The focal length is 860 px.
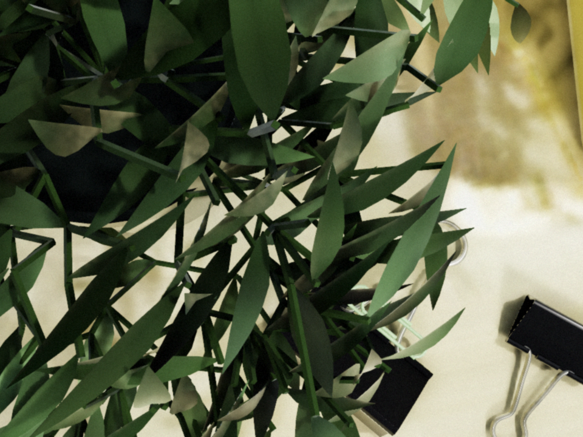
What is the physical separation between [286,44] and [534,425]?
0.235m

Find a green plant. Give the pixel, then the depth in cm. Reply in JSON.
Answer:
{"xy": [87, 101], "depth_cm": 11.9}

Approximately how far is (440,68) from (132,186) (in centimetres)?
5.6

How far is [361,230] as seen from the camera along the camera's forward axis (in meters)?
0.177

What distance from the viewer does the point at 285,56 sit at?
0.360 ft

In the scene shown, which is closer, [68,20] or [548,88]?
[68,20]

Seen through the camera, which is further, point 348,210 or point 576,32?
point 576,32

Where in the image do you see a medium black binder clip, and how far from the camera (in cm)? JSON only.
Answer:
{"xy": [558, 348], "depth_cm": 29.9}

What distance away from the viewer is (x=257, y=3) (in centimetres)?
10.4

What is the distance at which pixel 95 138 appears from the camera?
0.139 metres

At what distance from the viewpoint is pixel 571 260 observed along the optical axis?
0.312 metres

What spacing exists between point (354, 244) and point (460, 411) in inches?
6.61

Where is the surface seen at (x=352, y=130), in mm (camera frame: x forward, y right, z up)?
(133, 9, 14)

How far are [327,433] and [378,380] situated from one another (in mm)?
66

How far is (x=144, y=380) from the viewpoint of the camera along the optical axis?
0.134 m

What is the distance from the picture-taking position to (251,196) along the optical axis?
5.78 inches

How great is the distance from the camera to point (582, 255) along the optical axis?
31.2cm

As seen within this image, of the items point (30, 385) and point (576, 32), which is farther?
point (576, 32)

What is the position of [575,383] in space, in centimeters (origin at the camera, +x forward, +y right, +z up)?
(30.6, 10.1, -5.9)
